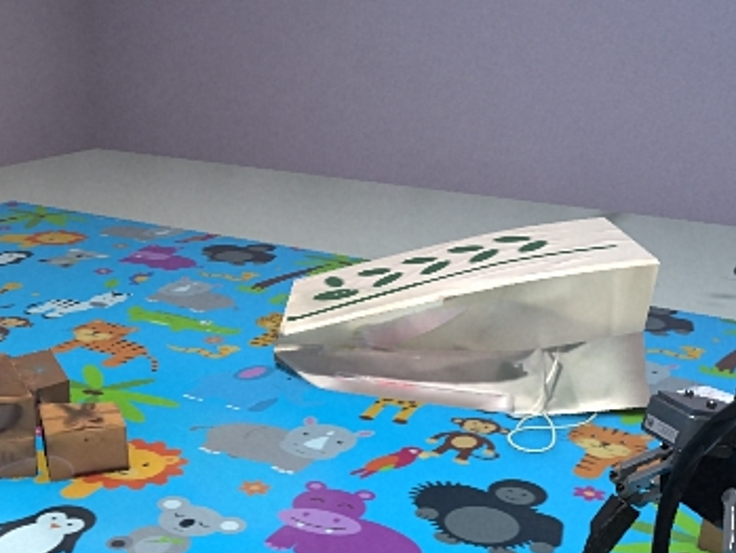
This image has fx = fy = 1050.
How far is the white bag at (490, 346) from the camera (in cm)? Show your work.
True size ≈ 41.6 cm
Edge pixels: (304, 378), (645, 321)
Size in pixels = √((645 − 304)² + (378 − 321)²) = 346 px
Distance from the camera = focal length × true size ÷ size in pixels = 1050 × 41.6 ÷ 346 = 126.2 cm
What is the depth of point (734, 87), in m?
2.114
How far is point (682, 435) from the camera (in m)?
0.626
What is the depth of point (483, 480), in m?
1.082
